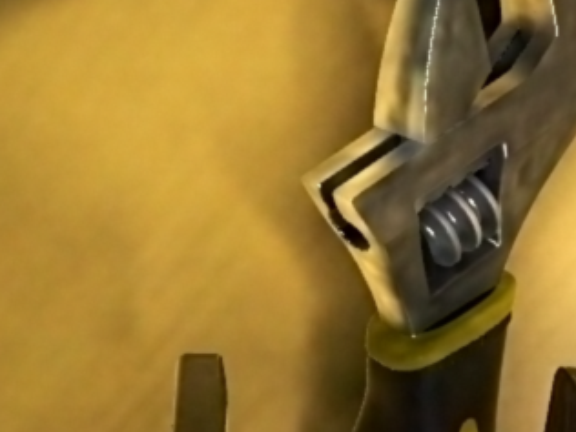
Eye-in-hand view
Which of the two, the point at (350, 190) or the point at (365, 73), is further from the camera? The point at (365, 73).
What's the camera's distance to the point at (420, 307)? 167mm.
what's the real distance the point at (365, 73) to the point at (420, 307) 42mm.
Report the point-to-point distance between the point at (350, 190) and the point at (201, 81). 44mm.
how far the point at (199, 205) from the point at (30, 261) 33mm.
